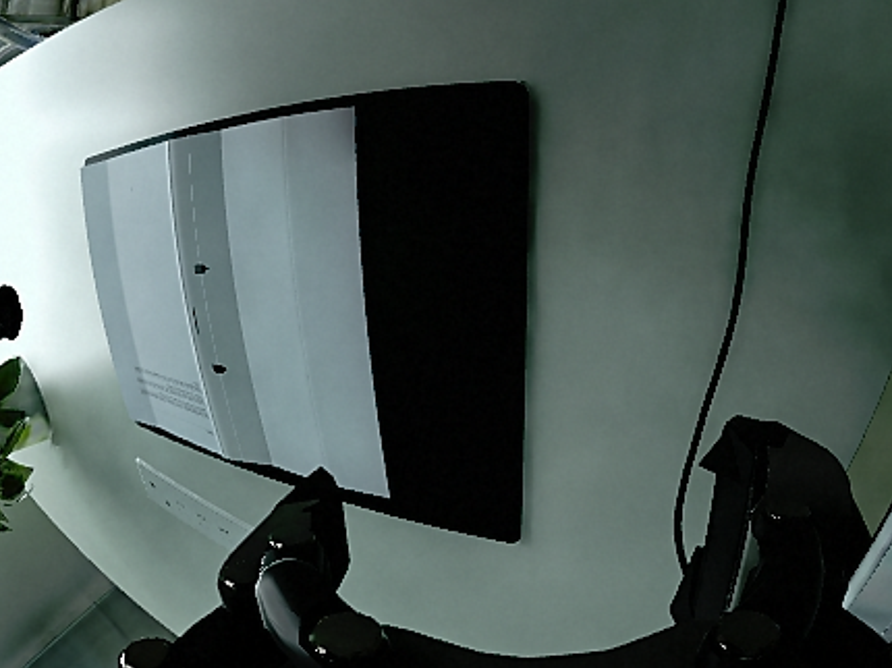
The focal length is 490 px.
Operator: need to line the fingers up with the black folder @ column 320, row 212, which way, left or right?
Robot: left
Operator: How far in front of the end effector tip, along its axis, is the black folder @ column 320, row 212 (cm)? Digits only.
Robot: 19
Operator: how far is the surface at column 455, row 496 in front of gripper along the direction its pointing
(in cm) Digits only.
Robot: 22
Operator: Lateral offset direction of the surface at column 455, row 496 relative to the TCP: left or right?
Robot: left
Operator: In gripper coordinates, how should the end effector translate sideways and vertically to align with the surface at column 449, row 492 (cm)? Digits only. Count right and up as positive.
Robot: -5, -10
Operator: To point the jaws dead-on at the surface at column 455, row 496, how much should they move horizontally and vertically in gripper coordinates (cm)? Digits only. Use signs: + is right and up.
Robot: -5, -11
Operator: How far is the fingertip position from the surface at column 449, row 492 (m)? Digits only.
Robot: 0.25
